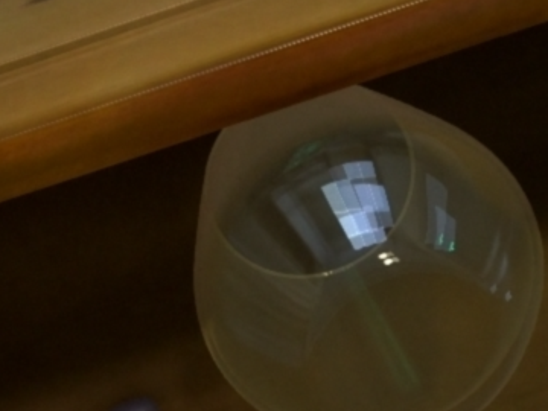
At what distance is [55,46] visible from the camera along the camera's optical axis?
0.19m

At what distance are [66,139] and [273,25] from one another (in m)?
0.04

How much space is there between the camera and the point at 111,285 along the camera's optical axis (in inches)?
13.02

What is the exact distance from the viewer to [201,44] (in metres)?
0.18

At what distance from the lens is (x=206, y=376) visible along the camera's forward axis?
0.35 meters

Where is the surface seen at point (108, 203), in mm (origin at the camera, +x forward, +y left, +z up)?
(319, 53, 1)

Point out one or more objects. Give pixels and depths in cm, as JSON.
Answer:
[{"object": "clear stemless glass", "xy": [312, 297], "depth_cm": 22.2}]

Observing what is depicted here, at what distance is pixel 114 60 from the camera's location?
7.17 inches

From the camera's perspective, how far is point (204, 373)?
1.148 feet

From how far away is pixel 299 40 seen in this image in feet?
0.56

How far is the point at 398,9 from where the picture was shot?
173 mm

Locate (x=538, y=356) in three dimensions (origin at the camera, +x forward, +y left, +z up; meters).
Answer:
(0.371, -0.095, -0.055)
